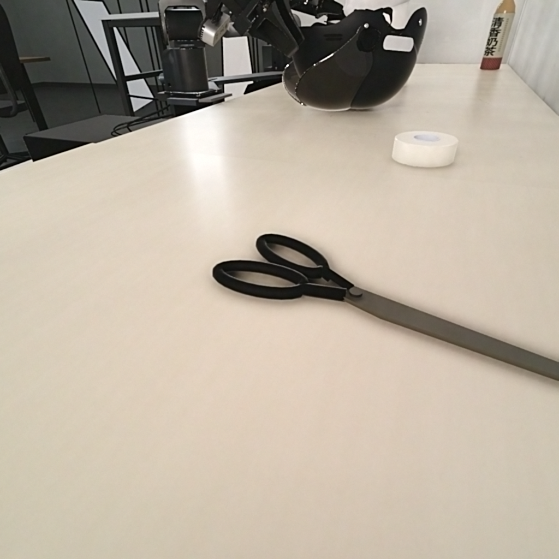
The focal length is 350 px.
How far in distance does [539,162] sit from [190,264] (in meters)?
0.435

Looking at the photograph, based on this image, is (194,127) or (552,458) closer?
(552,458)

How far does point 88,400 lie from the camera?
0.164 metres

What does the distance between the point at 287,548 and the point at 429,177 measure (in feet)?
1.230

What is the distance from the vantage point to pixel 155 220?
320 mm

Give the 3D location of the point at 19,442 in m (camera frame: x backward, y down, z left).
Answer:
(-0.148, 0.068, 0.109)

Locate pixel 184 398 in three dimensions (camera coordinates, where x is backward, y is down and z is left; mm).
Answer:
(-164, 55, 44)

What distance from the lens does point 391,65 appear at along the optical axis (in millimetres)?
613

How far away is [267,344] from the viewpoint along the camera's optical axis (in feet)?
0.624

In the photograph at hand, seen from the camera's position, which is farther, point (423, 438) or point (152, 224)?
point (152, 224)

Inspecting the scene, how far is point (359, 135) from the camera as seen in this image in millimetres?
560

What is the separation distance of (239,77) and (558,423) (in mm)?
1242

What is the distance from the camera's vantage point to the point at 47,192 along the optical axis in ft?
1.255

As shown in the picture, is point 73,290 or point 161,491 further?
point 73,290

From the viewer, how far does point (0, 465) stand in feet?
0.461

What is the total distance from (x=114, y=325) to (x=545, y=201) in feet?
1.240

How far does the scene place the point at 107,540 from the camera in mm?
119
